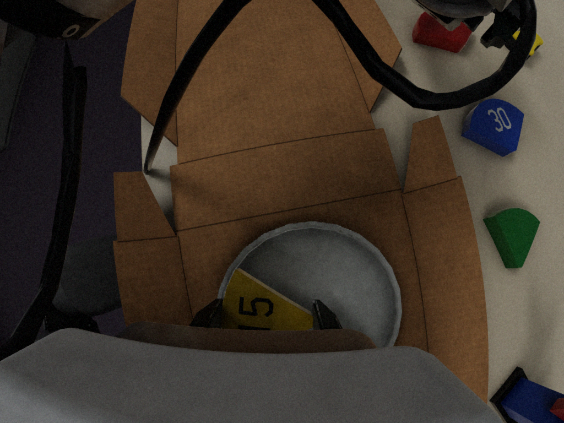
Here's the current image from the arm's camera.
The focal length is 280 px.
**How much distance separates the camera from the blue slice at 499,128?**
0.175 metres

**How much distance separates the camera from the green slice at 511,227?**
0.162 metres

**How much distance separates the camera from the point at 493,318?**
0.166 metres

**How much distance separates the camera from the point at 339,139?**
0.187 metres

